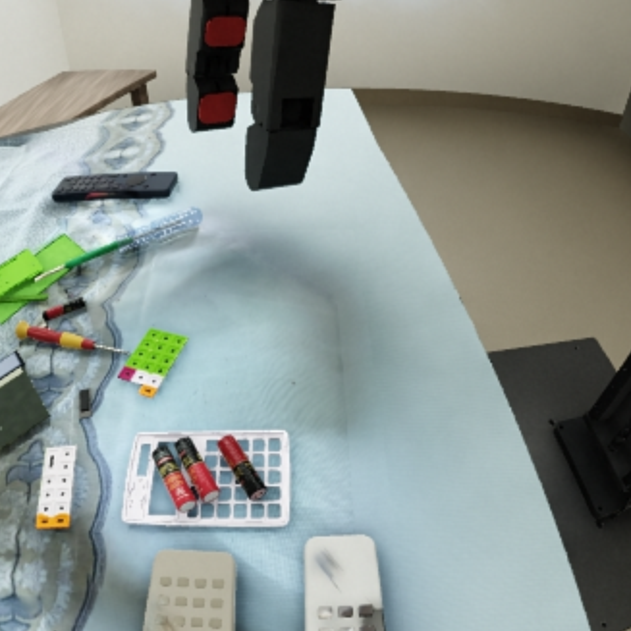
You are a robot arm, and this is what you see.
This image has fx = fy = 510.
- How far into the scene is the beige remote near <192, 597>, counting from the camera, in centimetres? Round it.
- 25 cm
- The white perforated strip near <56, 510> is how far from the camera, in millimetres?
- 301 mm
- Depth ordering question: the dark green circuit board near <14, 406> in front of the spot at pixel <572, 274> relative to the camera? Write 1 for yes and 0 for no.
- 1
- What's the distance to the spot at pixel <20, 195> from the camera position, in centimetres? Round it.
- 61 cm
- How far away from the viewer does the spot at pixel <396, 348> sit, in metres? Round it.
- 0.42 m
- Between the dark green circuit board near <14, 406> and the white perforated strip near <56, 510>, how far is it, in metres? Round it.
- 0.11 m
